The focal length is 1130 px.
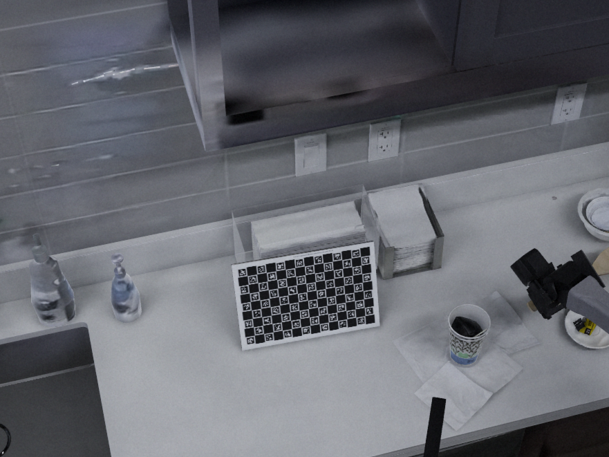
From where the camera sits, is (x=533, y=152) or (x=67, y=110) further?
(x=533, y=152)

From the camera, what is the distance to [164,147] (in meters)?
2.344

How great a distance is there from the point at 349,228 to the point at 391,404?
16.00 inches

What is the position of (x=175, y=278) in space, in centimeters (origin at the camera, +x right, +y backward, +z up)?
(-29.5, -257.5, -11.4)

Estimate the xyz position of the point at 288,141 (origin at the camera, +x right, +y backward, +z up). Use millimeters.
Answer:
(-34, -2428, 188)

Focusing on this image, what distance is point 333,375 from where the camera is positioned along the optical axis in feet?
7.864

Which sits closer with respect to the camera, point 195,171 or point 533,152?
point 195,171

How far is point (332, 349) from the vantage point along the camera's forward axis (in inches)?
96.15

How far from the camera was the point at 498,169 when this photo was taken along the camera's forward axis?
2659 mm

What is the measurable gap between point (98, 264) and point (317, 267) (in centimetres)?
50.4

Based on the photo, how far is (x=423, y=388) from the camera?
2373 mm

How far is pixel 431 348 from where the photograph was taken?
2441 mm

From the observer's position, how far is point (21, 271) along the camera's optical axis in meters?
2.470

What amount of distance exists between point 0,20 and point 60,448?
97.2cm

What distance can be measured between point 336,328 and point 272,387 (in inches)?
7.82

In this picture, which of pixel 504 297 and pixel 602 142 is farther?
pixel 602 142

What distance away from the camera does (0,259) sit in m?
2.456
